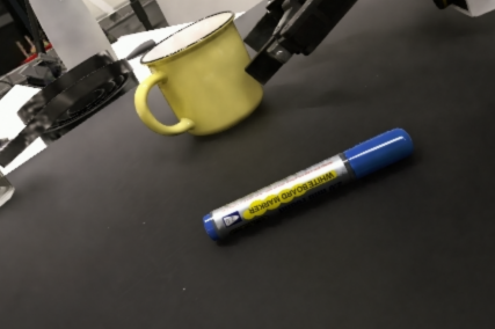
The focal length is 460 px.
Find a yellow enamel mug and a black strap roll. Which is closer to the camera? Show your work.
Yellow enamel mug: pixel (216, 77), depth ≈ 38.9 cm
Black strap roll: pixel (62, 108), depth ≈ 70.9 cm
Comparison: 38.9 < 70.9
Answer: yellow enamel mug
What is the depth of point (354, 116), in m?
0.332
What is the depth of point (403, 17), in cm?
45.1
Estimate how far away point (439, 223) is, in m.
0.212
